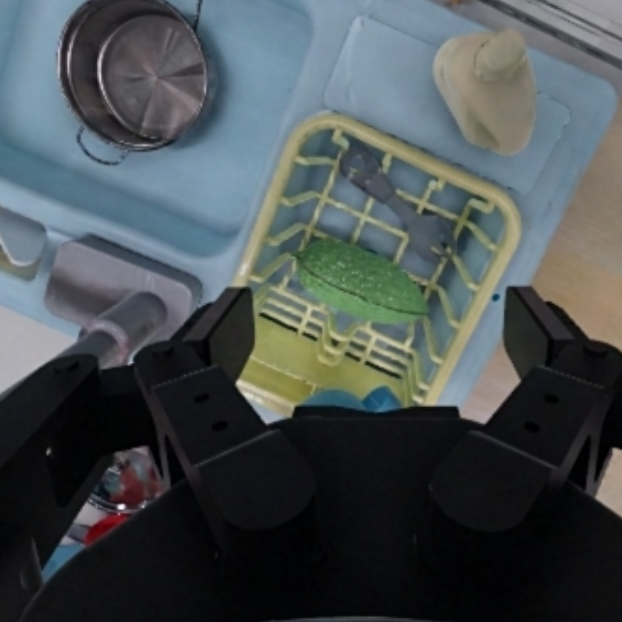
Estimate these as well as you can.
Find the distance between the cream lumpy toy at (473, 87) and the yellow-green dish rack at (283, 368). [centimeters] No need to be exact. Don't use digits. Twenty centimetres.
Give me the depth of the gray utensil at (428, 231). [centimeters] No need to be exact. Don't use digits. Thirty-one centimetres.
Camera-to-cream lumpy toy at (473, 87) range, in centimeters? No need to be exact. Don't use digits. Fifteen centimetres.
